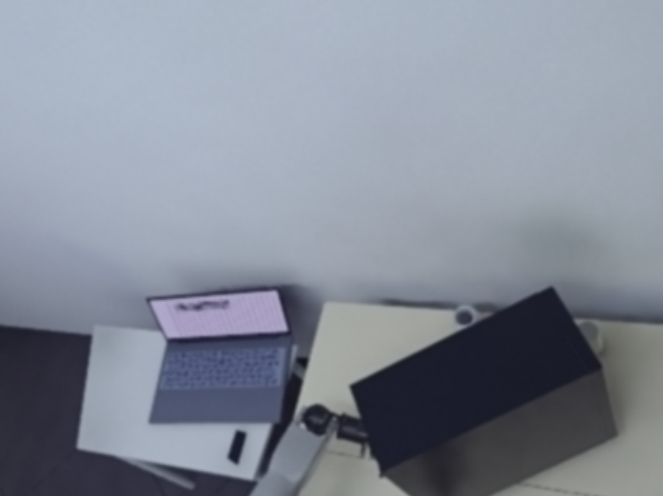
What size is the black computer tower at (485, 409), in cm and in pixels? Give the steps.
Physical size: about 43.6 cm
Endpoints: (378, 462), (595, 355)
Size in the image = sqrt((595 - 378)^2 + (462 - 355)^2) = 242 px
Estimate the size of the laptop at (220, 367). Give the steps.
Physical size: about 39.3 cm
Endpoints: (218, 291), (222, 423)
Size in the image = sqrt((222 - 218)^2 + (423 - 291)^2) = 132 px
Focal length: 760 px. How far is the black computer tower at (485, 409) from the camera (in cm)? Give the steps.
Depth = focal length * physical size / size in the image = 760 * 43.6 / 242 = 136.9 cm
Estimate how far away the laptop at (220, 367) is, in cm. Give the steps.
Depth = focal length * physical size / size in the image = 760 * 39.3 / 132 = 226.3 cm
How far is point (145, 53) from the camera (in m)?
1.447
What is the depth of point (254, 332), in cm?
232.5
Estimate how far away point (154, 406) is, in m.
2.358
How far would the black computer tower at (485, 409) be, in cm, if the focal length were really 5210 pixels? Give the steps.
Depth = focal length * physical size / size in the image = 5210 * 43.6 / 242 = 938.7 cm
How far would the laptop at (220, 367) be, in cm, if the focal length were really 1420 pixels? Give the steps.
Depth = focal length * physical size / size in the image = 1420 * 39.3 / 132 = 422.8 cm
